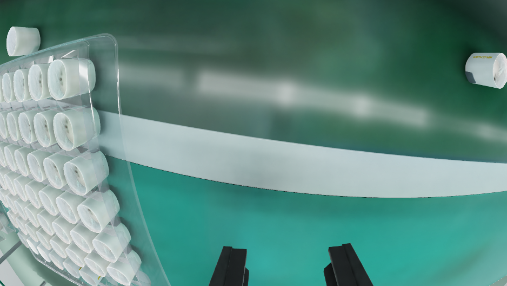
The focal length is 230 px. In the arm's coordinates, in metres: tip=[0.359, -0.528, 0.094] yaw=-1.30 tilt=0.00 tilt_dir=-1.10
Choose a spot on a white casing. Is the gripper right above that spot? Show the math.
White casing: pixel (85, 171)
Spot straight below the gripper: (281, 193)
Offset right in the picture ~ -0.155 m
Offset up in the picture ~ 0.026 m
Picture right, in the arm's axes = (cos(yaw), sin(yaw)) = (cos(-1.30), sin(-1.30)) = (0.267, -0.964)
Picture up, in the arm's axes = (-sin(yaw), cos(yaw)) = (0.964, 0.267)
Move = offset right * picture right + offset up * picture up = -0.155 * (0.267, -0.964) + 0.026 * (0.964, 0.267) = (-0.016, 0.156) m
Goal = tip + move = (0.359, -0.528) + (-0.016, 0.156) = (0.343, -0.372) m
Distance to move = sqrt((-0.016)**2 + 0.156**2) = 0.157 m
Lined up (within 0.02 m)? 0.157 >= 0.02, so no
